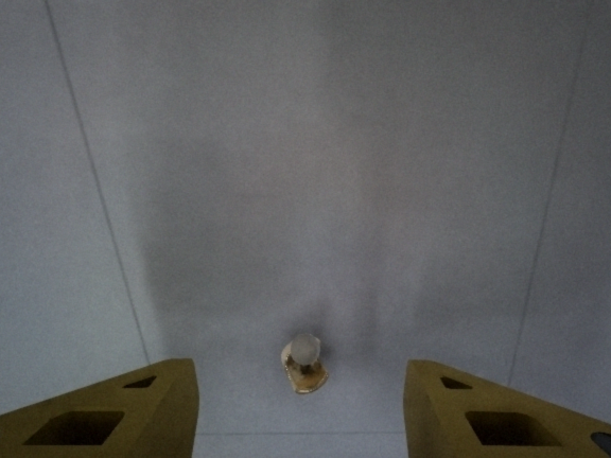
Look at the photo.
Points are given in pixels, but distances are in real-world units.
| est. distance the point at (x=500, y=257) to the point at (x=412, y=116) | 3.7 cm |
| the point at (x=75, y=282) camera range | 10.2 cm |
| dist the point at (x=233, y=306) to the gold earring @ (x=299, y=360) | 2.0 cm |
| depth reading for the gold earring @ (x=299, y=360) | 9.7 cm |
